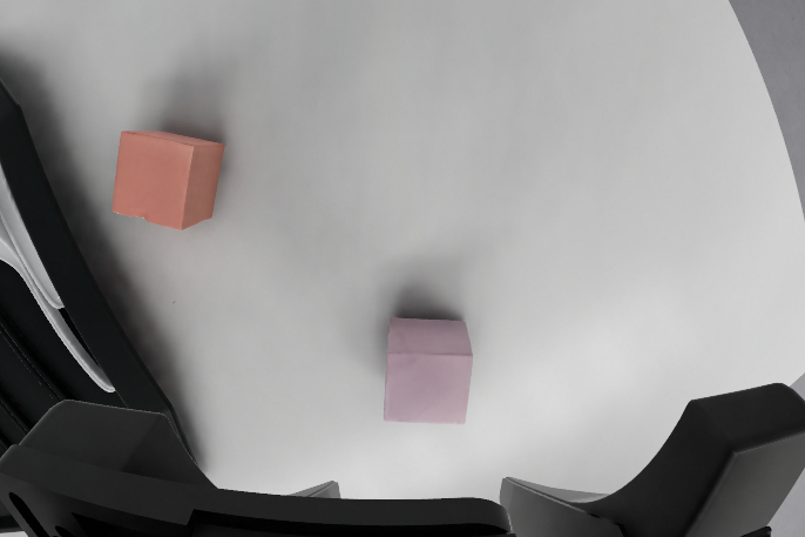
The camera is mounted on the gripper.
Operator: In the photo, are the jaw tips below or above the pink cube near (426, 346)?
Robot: In the photo, the jaw tips are below the pink cube near (426, 346).
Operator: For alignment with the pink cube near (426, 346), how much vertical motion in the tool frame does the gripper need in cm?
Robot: Should be 3.2 cm up.
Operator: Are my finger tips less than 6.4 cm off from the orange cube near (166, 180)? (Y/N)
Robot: N
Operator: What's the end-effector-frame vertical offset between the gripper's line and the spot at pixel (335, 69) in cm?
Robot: It's 13.8 cm up.
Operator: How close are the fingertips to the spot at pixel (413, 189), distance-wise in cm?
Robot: The gap is 11.9 cm.
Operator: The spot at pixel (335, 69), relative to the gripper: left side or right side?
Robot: I'd say left.
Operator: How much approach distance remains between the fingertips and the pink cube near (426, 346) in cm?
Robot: About 4.7 cm, forward only.
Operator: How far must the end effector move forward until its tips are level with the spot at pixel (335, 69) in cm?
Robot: About 8.5 cm along the axis.
